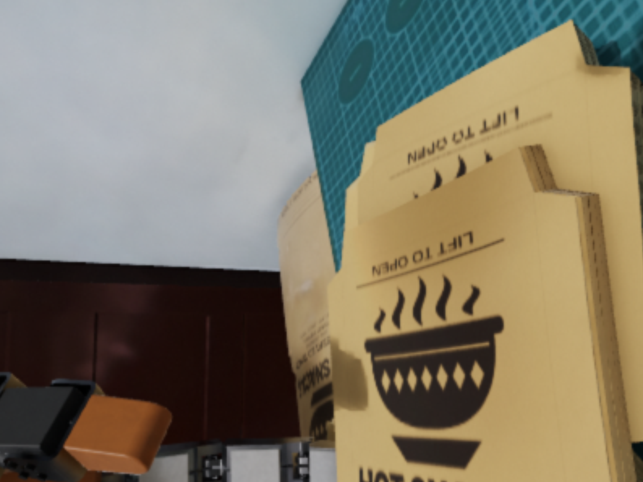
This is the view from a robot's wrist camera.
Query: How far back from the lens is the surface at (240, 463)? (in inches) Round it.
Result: 16
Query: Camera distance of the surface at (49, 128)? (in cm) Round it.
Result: 62
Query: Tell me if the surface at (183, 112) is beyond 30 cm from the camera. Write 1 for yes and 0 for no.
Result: 1
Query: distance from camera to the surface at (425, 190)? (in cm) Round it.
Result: 33
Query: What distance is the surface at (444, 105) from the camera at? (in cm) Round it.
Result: 32
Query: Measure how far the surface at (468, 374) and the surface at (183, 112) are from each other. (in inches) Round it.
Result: 18
